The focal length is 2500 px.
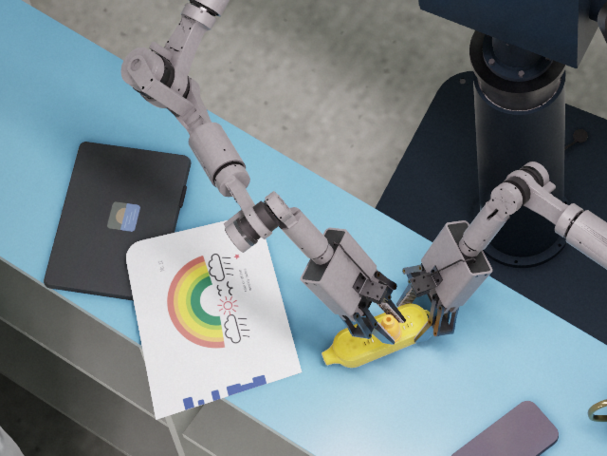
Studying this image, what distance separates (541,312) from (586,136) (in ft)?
2.853

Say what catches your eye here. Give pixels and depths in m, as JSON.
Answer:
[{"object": "white rainbow sheet", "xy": [187, 346], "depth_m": 3.965}]

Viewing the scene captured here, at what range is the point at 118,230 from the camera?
4.064 meters

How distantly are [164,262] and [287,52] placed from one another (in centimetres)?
124.6

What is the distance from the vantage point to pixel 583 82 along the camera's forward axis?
16.709ft

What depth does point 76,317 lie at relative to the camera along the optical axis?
447.1cm

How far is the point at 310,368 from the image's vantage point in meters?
3.941

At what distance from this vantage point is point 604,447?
12.603 ft

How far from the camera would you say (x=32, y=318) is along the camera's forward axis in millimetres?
4477

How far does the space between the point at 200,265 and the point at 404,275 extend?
0.328 metres

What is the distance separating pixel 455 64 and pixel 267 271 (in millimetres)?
1252

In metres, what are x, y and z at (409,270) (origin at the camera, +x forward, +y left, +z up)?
(3.901, -0.165, -0.066)

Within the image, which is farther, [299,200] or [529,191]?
[299,200]

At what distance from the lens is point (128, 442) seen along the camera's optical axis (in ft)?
15.620

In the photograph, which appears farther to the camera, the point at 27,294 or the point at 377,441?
the point at 27,294

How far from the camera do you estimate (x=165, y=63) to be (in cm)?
374.7

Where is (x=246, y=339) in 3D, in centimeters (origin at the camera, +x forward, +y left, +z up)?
(396.3, 9.1, -17.6)

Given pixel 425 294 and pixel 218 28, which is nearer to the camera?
pixel 425 294
